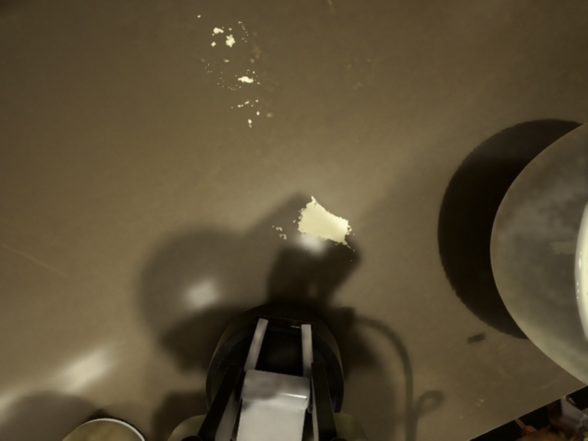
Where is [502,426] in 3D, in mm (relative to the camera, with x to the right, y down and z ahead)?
(371, 367, 332)

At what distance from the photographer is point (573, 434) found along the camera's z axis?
0.28 m

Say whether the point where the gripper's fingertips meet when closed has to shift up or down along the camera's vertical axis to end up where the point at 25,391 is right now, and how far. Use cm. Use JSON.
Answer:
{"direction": "down", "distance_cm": 3.9}

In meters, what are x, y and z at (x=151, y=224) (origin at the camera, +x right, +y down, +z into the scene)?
(-0.109, 0.003, 0.142)

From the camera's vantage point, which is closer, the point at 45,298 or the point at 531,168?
the point at 531,168

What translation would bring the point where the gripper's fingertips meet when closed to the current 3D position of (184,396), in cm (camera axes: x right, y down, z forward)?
(-7.4, 4.4, 3.5)

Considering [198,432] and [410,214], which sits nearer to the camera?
[198,432]

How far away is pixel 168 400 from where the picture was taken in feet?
0.47

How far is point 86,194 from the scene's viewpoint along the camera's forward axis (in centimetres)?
14.2

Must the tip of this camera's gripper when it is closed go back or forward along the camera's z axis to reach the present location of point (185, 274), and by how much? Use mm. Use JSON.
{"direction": "forward", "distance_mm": 34}

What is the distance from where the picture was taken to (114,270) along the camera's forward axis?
14.3cm

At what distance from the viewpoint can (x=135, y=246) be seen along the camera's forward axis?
0.468 ft

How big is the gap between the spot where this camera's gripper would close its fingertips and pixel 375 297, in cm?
8.7

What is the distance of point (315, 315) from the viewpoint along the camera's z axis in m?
0.14

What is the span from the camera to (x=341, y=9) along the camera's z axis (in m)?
0.14

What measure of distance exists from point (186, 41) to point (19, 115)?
0.14 m

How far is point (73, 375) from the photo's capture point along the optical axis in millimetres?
143

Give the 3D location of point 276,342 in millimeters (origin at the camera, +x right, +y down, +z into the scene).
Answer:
(-11, 76, 117)

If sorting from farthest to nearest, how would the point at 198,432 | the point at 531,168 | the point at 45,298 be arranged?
the point at 45,298
the point at 531,168
the point at 198,432

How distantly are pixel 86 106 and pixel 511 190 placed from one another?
295 mm

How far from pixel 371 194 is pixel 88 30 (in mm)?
248

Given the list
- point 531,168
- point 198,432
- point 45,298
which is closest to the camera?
point 198,432

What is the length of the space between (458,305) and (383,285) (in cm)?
6.1

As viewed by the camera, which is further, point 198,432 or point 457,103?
point 457,103

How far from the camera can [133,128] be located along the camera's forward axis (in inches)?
5.58

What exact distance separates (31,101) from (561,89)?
1.327 feet

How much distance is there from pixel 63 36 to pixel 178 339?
0.24 m
